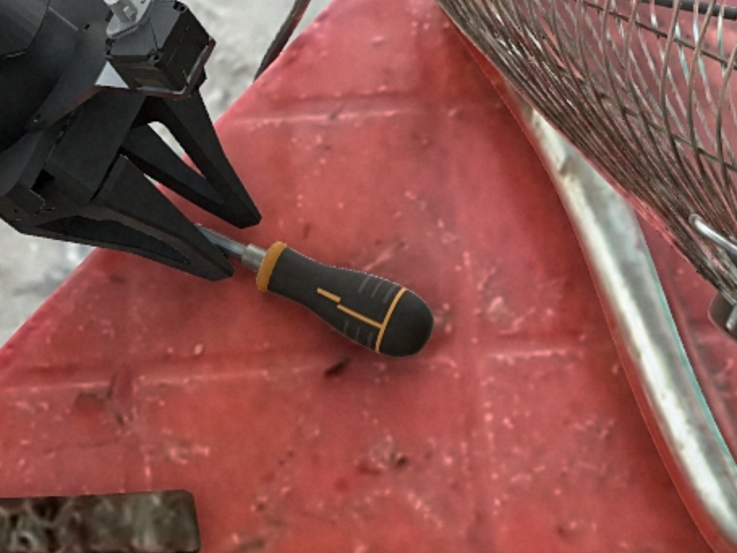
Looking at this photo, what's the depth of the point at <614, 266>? 1.67 meters.
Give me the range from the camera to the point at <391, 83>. 1.72 meters.
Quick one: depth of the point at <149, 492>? 1.64 meters.
